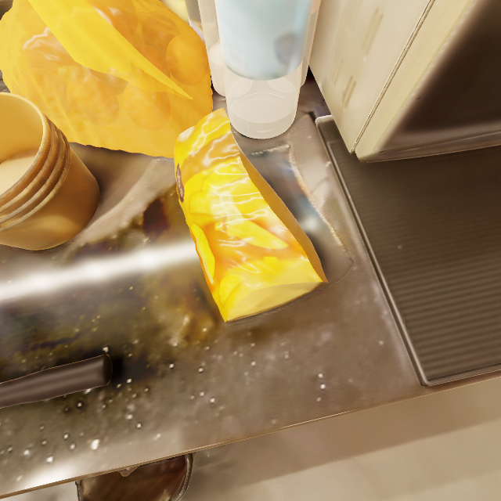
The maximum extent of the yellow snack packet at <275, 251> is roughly 190 millimeters.
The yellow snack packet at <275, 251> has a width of 97 millimeters.
